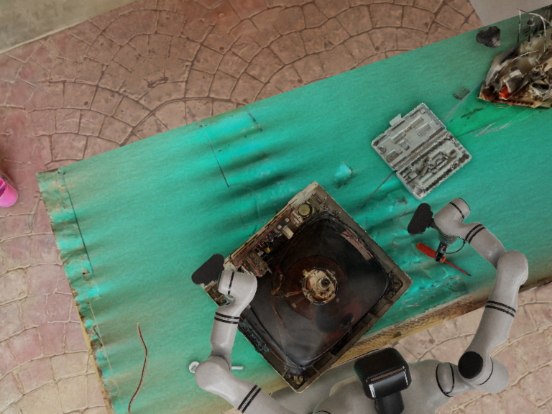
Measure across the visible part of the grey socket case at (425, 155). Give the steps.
True size ≈ 26.6 cm
Endpoints: (393, 119), (445, 179)
Size in pixels = √((445 − 393)² + (179 − 119)²) = 79 px
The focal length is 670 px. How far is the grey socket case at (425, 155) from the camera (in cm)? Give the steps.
Depth = focal length × true size ÷ size in pixels = 670 × 26.6 ÷ 79 = 225.6 cm
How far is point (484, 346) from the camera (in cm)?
156.3
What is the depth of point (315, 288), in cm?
181.1
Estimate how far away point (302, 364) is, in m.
1.971
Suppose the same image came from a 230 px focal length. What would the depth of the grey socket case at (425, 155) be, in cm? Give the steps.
Depth = focal length × true size ÷ size in pixels = 230 × 26.6 ÷ 79 = 77.4 cm
